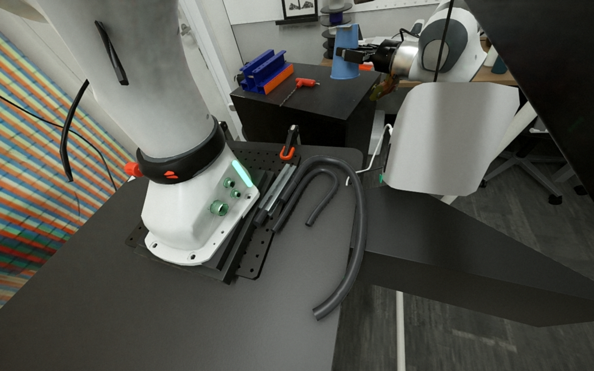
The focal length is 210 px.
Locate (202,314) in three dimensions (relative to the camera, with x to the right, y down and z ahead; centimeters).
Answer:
(-15.2, 20.8, 33.3)

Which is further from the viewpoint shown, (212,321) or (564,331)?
(564,331)

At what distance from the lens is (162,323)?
1.093ft

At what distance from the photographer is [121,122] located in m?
0.242

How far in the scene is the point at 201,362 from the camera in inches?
11.59

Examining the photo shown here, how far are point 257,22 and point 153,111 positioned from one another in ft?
6.161

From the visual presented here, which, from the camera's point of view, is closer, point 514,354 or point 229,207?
point 229,207

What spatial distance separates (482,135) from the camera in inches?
9.95

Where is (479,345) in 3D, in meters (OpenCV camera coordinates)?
(0.849, 0.745, 0.960)

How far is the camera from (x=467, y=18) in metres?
0.374

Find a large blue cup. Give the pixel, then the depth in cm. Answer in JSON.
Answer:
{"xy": [349, 70], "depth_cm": 62.1}

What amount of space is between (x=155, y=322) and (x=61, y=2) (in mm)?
405

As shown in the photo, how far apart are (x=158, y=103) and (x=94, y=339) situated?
0.395 m

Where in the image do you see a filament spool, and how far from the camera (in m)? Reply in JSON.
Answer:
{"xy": [331, 8], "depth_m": 1.292}

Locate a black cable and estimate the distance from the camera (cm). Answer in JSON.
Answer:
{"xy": [357, 249], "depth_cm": 34.4}

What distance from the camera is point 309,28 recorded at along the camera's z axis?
159.7 centimetres

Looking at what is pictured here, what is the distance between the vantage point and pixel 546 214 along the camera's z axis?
1279 millimetres

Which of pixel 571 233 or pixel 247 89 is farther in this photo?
pixel 571 233

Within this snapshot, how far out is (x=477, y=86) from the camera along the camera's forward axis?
0.230 meters

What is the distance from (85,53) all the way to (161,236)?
9.49 inches

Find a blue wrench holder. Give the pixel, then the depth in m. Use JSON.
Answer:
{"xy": [263, 68], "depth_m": 0.733}
